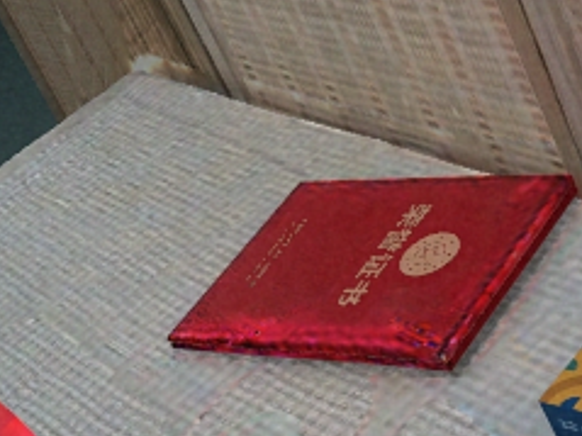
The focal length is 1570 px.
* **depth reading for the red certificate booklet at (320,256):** 38.3 in.
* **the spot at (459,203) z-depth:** 37.2 in.
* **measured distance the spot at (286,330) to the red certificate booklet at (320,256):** 2.6 in.
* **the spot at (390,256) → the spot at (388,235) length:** 1.0 in.
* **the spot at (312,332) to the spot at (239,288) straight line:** 3.7 in.
